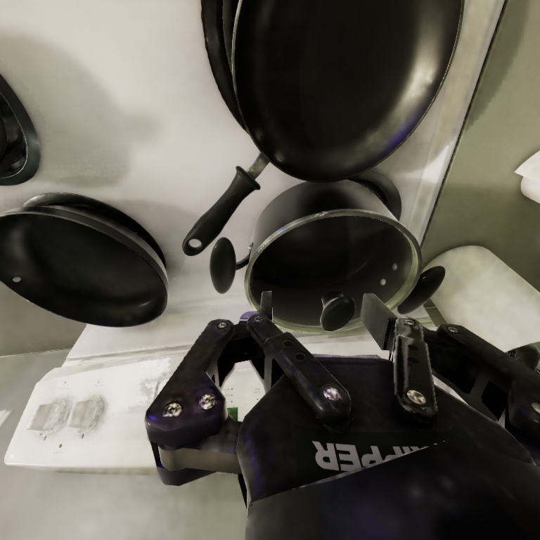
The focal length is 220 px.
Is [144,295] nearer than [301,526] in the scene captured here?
No

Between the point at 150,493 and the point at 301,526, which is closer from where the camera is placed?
the point at 301,526

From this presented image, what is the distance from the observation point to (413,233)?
0.382 metres

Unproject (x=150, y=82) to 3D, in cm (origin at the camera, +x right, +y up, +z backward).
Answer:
(-13.4, 21.1, -24.9)

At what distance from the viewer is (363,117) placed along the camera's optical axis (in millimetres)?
258

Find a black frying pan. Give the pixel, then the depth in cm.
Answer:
(316, 91), 24.1 cm

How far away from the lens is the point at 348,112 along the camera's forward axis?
254 mm

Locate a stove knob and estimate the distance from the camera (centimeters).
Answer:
(52, 420), 37.6 centimeters

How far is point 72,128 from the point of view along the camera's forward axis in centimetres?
27.7

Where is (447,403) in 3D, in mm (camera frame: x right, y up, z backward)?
(59, -44, -74)

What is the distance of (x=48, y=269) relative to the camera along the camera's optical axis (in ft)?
1.357

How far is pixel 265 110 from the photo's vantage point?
251mm

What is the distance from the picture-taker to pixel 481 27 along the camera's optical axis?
215 mm

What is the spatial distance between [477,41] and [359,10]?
12.8cm

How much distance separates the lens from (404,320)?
0.117 metres

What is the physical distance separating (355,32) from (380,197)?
0.618ft

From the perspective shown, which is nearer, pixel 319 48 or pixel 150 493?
pixel 319 48

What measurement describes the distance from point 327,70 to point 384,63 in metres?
0.058

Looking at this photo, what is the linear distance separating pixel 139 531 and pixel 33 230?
504mm
